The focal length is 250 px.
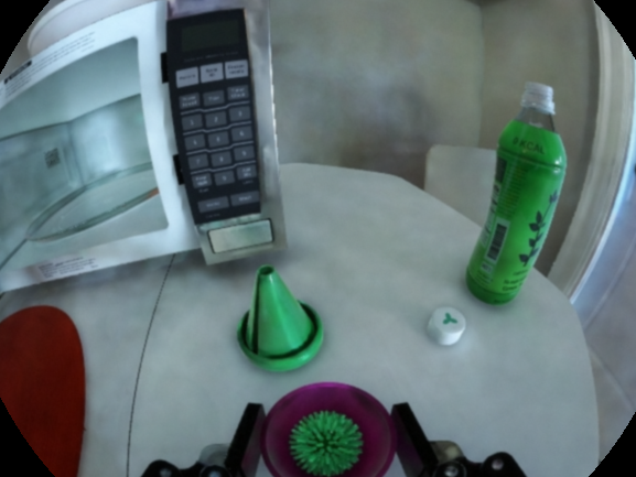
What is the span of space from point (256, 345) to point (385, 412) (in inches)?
4.38

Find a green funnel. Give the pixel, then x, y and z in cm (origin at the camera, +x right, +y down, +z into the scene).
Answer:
[289,328], at (-2.0, 6.3, 16.4)

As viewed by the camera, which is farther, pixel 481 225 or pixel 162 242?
pixel 481 225

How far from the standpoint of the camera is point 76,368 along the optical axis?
12.9cm

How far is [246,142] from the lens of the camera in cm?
19.9

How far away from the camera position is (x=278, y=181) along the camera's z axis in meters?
0.224

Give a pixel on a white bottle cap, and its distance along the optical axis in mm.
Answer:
(446, 323), 172 mm

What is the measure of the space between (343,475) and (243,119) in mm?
256

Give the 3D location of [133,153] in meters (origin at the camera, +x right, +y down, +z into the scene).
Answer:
(-0.487, -0.222, 0.502)

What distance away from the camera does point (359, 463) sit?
9.0 centimetres

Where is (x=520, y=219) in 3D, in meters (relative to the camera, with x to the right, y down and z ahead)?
(0.160, -0.014, 0.150)

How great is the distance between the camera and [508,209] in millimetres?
155

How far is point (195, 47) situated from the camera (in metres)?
0.142

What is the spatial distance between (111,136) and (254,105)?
580mm

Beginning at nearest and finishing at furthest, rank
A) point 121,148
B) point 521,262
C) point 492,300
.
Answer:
point 521,262, point 492,300, point 121,148

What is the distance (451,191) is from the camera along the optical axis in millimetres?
510

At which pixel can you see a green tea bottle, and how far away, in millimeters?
(499, 266), 176 millimeters

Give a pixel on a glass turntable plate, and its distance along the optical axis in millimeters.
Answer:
(82,215), 280 millimeters

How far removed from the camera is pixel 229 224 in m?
0.229

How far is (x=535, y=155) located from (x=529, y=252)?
3.32 inches

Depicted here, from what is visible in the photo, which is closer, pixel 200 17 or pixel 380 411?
pixel 380 411
